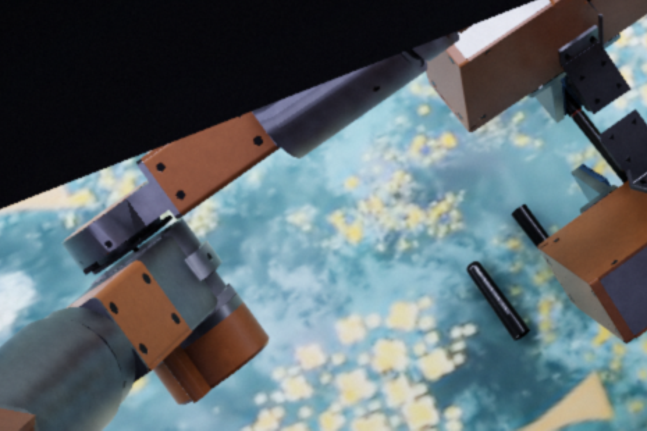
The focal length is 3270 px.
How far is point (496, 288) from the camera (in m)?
2.042
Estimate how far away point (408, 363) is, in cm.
204.2
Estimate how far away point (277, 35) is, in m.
1.436
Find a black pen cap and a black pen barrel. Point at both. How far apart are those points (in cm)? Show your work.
Black pen cap: pixel (490, 288), depth ≈ 203.9 cm
Black pen barrel: pixel (523, 218), depth ≈ 205.4 cm
Gap across the image ≈ 4.8 cm
Depth gap = 205.4 - 203.9 = 1.5 cm
Distance = √(gap across the image² + depth gap²) = √(4.8² + 1.5²) = 5.0 cm
